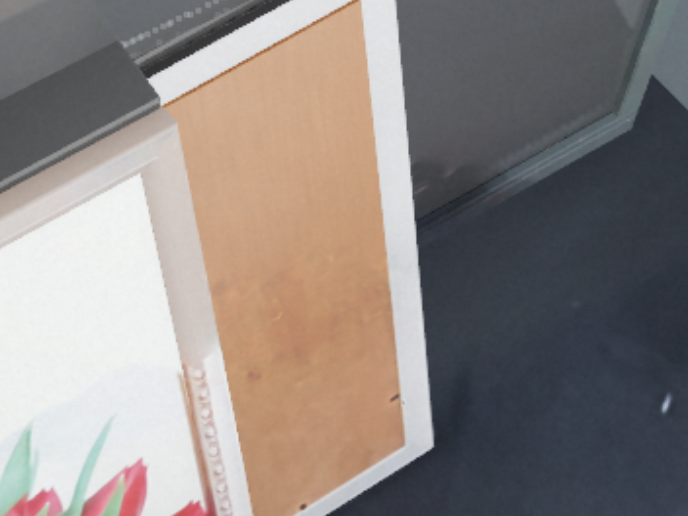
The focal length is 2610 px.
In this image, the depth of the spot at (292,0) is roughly 1.47 m.
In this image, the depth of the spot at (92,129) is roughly 1.39 m.
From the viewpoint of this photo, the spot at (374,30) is 1.53 m away.
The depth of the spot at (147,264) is 1.46 m.
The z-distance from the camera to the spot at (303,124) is 1.54 m.
